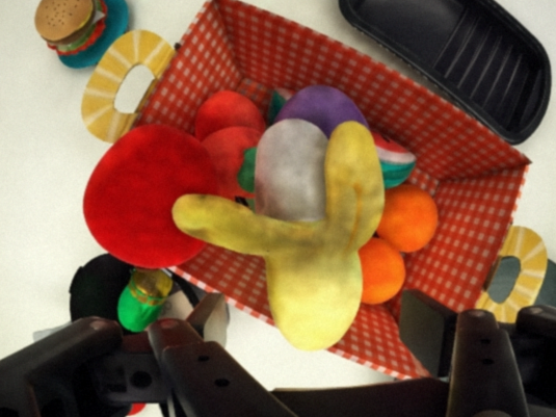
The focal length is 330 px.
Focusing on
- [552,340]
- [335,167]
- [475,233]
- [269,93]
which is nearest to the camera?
[552,340]

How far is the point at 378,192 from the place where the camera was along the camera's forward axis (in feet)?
0.44

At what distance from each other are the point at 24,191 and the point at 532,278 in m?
0.49

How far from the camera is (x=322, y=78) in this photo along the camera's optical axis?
0.755 feet

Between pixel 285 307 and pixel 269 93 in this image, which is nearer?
pixel 285 307

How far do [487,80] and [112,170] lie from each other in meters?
0.36

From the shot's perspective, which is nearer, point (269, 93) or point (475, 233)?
point (475, 233)

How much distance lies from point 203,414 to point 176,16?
0.35 meters

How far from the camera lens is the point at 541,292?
28.0cm

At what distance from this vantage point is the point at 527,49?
0.886ft

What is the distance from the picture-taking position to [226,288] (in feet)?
0.65

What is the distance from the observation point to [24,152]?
11.61 inches

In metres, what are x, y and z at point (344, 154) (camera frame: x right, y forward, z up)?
(0.027, 0.130, 0.022)

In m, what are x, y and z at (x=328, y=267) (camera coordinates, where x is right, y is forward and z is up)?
(0.021, 0.135, -0.025)

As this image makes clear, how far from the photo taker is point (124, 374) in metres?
0.07

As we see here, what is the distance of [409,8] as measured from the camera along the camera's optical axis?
0.28 meters

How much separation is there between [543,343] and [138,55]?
246 mm

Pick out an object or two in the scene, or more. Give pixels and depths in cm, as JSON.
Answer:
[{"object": "plush banana", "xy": [313, 271], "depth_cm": 13.5}, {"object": "toy burger", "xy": [81, 15], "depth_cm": 23.8}, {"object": "red plush toy", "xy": [125, 176], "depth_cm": 14.2}, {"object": "black tray", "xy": [481, 80], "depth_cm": 28.1}, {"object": "plush orange", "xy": [401, 204], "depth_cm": 24.3}]
